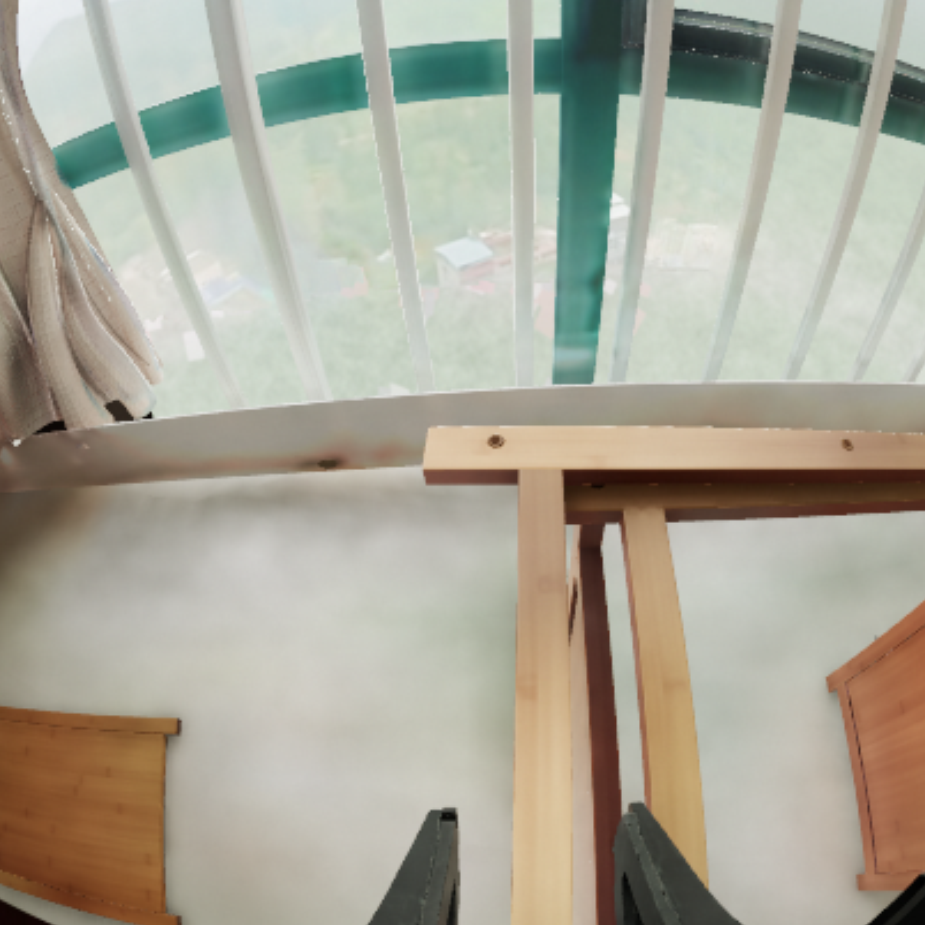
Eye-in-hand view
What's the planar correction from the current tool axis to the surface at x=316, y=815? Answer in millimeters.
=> 180 mm left, 340 mm down
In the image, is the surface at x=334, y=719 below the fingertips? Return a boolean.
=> false
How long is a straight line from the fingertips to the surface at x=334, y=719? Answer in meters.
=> approx. 0.446 m
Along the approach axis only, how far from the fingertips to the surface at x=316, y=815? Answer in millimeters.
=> approx. 208 mm
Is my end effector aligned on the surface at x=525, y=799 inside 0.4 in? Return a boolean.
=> false
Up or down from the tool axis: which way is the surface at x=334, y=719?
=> down
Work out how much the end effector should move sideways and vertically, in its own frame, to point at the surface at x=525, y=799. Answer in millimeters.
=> 1 mm left, 27 mm down
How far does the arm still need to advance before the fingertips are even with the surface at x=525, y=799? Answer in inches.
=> approx. 1.0 in
